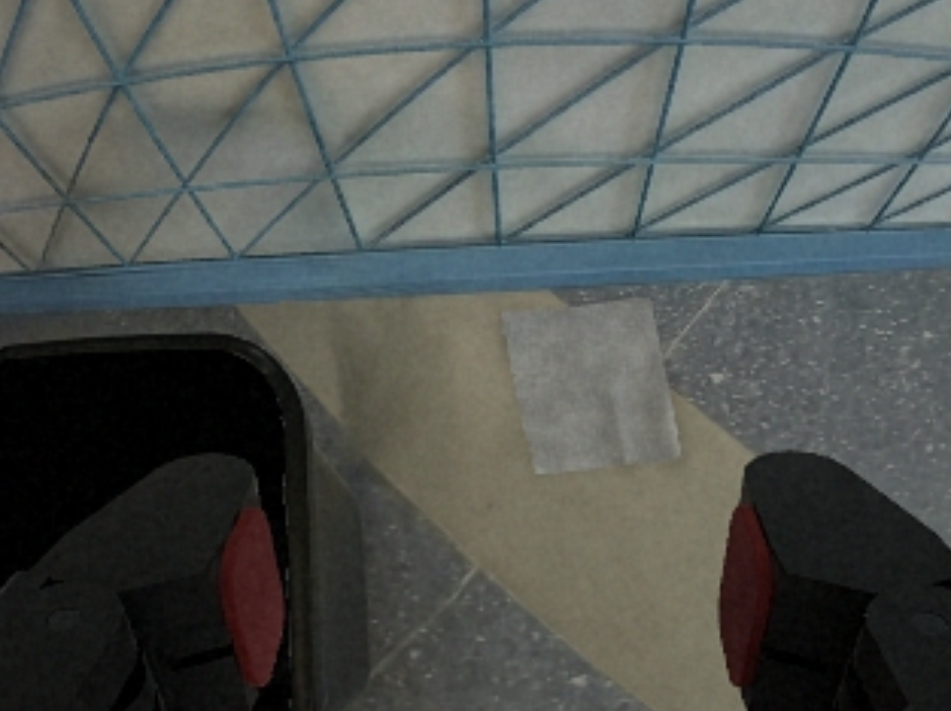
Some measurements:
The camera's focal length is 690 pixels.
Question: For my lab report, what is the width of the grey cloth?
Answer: 4.7 inches

